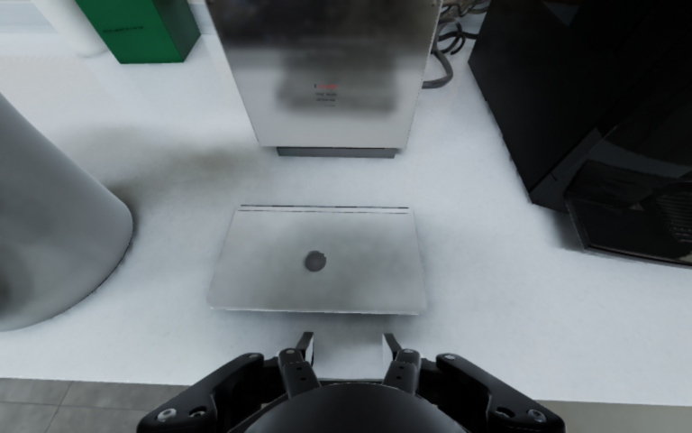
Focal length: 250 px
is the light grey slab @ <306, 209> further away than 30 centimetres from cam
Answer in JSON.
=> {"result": false}
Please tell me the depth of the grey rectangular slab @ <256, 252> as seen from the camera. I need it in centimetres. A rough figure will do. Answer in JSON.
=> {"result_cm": 22}
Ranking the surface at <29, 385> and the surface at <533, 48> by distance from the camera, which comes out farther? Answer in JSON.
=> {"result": "surface at <29, 385>"}
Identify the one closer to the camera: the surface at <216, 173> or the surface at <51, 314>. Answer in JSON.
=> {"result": "surface at <51, 314>"}
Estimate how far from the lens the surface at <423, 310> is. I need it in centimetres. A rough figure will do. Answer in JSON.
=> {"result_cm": 19}
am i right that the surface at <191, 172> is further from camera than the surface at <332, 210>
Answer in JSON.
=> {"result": true}
